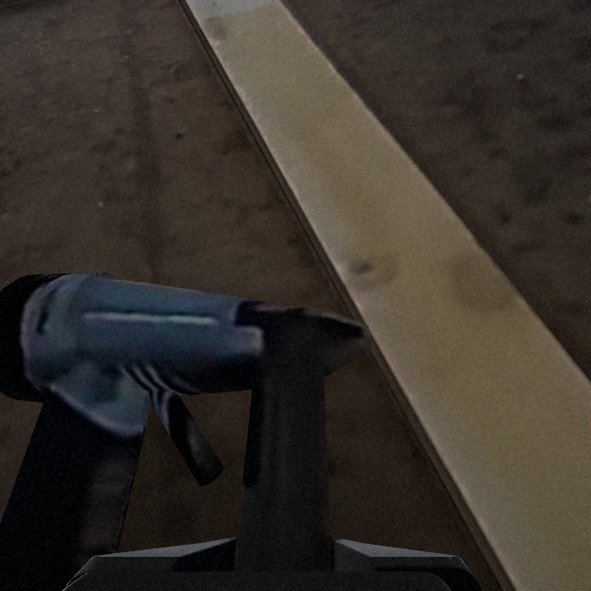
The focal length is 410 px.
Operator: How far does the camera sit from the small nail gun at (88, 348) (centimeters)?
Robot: 14.8 cm
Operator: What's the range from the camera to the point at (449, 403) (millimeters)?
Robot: 186 mm
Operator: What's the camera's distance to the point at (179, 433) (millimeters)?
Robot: 148 mm
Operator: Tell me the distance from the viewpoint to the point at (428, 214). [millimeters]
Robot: 240 mm
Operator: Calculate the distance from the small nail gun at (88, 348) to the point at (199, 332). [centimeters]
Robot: 3.9 cm
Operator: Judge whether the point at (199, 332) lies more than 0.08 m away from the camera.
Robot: yes
